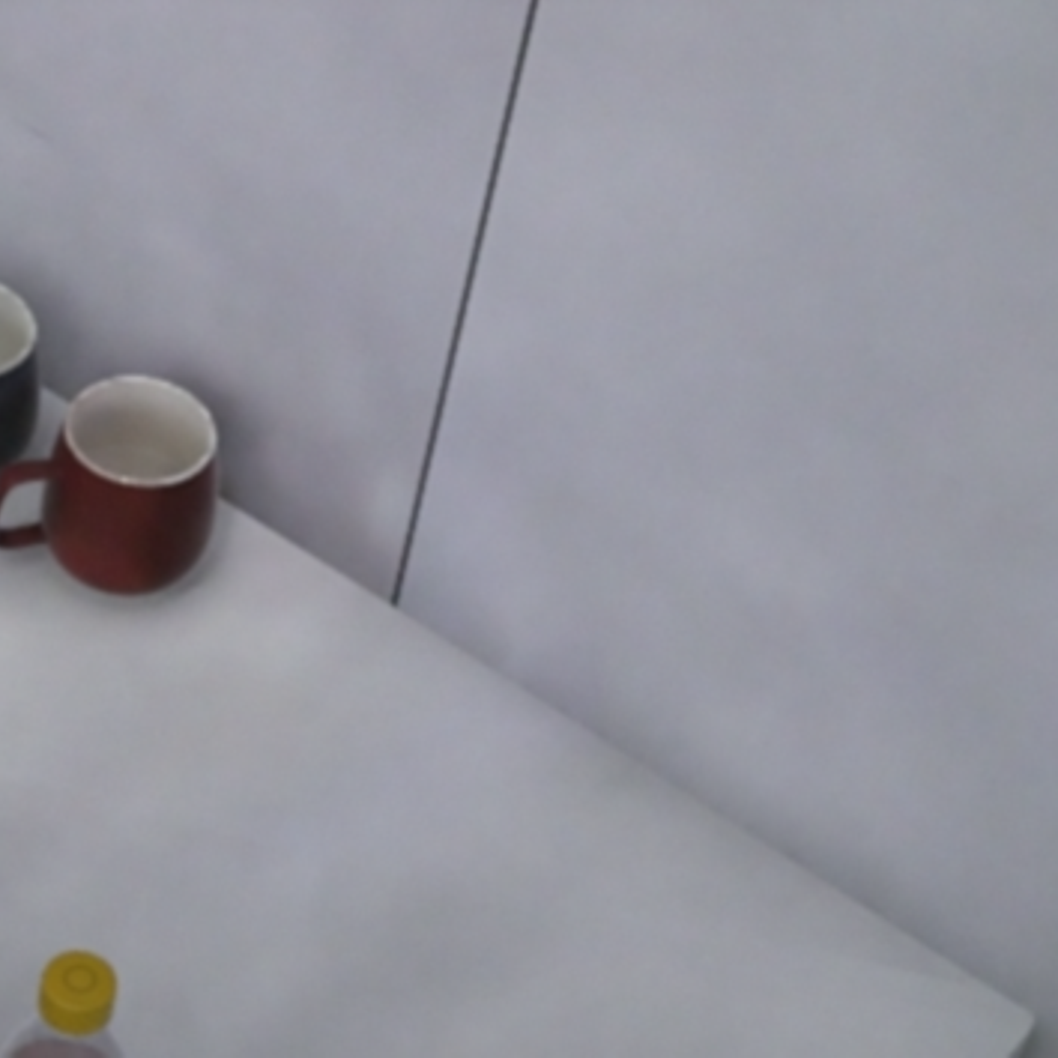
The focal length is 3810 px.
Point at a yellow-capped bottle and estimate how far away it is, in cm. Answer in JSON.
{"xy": [67, 993], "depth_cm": 150.5}
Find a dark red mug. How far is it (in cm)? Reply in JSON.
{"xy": [97, 476], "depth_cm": 192.8}
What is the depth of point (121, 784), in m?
1.901
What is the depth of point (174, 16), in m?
1.870
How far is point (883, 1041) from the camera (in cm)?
184.1
